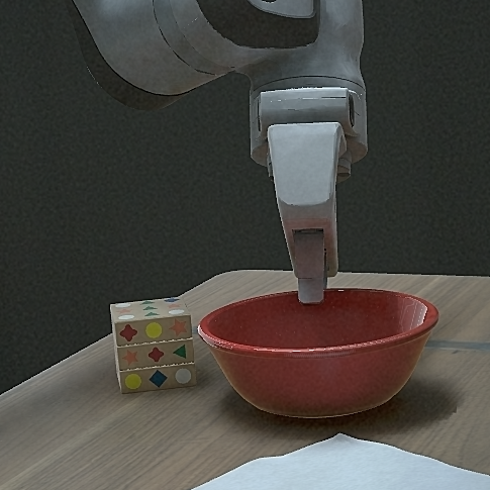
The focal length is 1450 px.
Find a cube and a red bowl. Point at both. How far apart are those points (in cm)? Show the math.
Cube: at (160, 351), depth ≈ 106.3 cm
Red bowl: at (324, 354), depth ≈ 92.8 cm
Gap across the image ≈ 10.6 cm
Depth gap = 106.3 - 92.8 = 13.5 cm
Straight-line distance = sqrt(gap across the image^2 + depth gap^2) = sqrt(10.6^2 + 13.5^2) = 17.2 cm
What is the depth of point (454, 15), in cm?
238.4
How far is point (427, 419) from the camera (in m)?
0.959
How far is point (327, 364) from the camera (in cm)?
93.5
